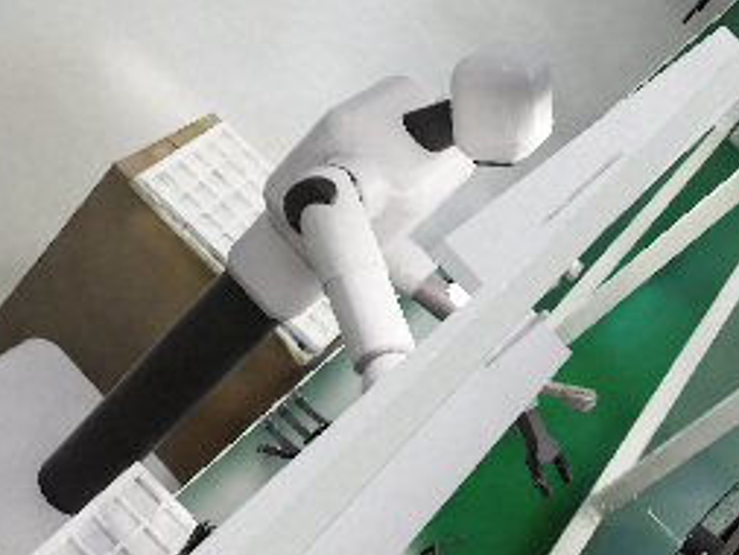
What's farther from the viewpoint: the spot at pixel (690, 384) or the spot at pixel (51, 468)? The spot at pixel (690, 384), by depth.
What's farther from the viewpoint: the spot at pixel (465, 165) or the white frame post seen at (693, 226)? The white frame post seen at (693, 226), by depth.
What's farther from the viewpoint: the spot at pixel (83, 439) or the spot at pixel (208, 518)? The spot at pixel (83, 439), by depth.
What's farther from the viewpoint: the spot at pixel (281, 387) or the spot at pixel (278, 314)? The spot at pixel (281, 387), by depth.
